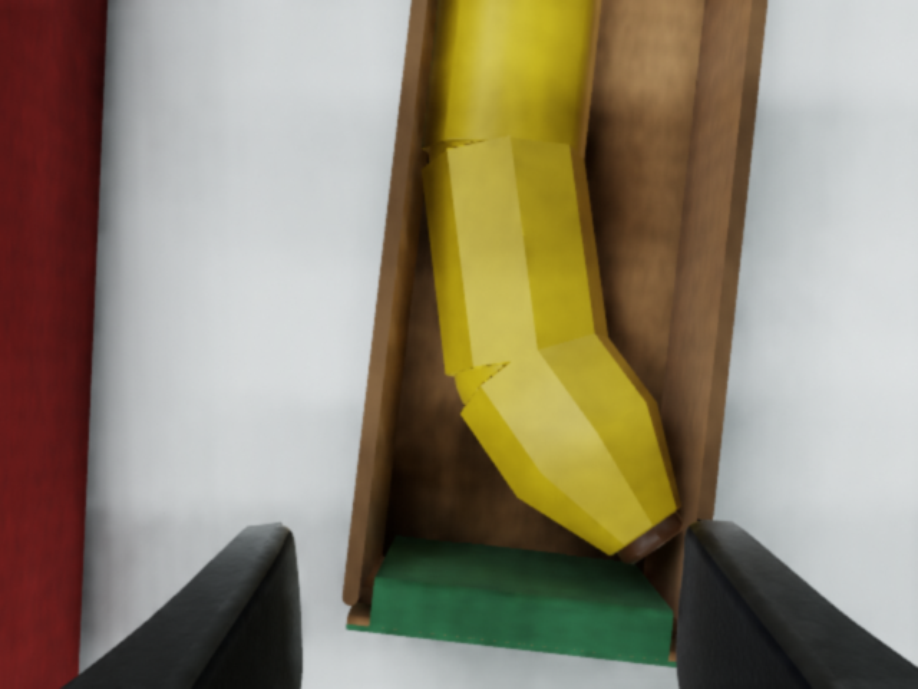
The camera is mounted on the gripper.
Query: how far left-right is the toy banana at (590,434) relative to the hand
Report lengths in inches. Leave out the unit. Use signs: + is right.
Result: 0.6
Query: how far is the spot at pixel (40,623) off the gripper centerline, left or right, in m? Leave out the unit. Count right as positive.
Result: -0.073
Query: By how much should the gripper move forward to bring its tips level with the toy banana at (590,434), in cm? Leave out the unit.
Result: 3.6
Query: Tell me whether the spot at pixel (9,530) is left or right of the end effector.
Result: left
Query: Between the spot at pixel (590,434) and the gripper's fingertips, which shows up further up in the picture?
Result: the spot at pixel (590,434)
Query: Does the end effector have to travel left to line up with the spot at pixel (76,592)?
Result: yep
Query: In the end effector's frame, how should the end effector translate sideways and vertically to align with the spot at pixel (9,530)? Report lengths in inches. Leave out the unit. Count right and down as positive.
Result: (-2.9, 0.5)
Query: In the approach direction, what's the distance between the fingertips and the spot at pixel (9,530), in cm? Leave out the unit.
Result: 3.3
